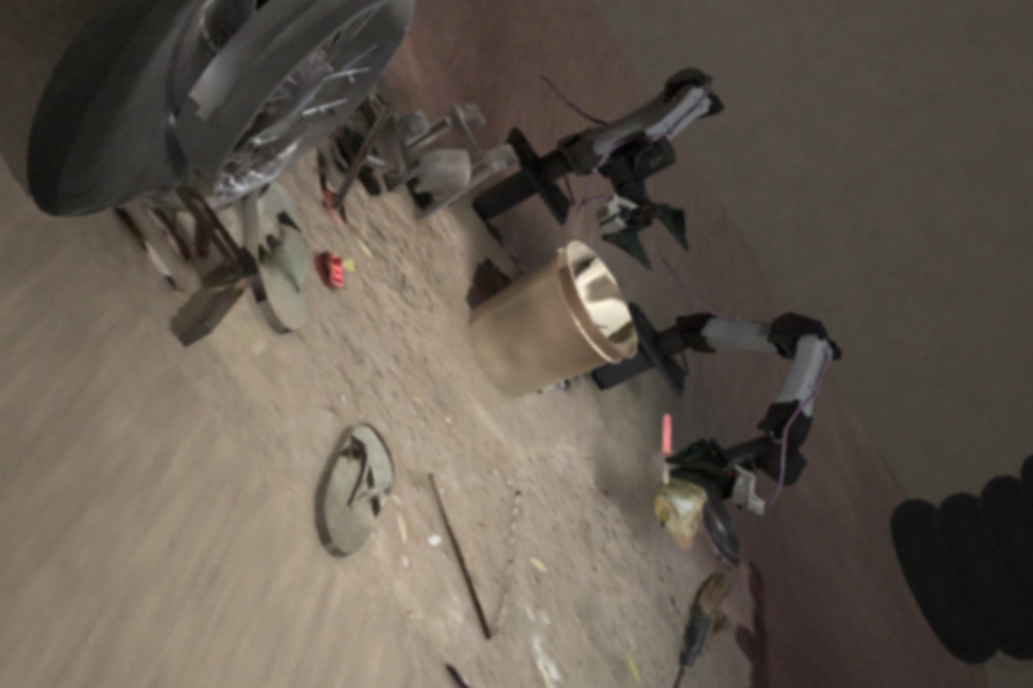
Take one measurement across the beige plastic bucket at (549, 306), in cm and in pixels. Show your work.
Actual size ≈ 21.8 cm
Edges: (524, 275), (574, 375)
Size in the image = √((574 − 524)² + (375 − 275)²) = 112 px
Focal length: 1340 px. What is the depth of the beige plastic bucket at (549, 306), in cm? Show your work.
Depth = focal length × actual size / size in the image = 1340 × 21.8 / 112 = 260.8 cm
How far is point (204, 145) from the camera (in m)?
1.920
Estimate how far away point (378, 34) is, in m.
2.164
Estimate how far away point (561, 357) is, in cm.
258.7
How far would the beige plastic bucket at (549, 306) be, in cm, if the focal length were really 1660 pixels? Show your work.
Depth = focal length × actual size / size in the image = 1660 × 21.8 / 112 = 323.1 cm
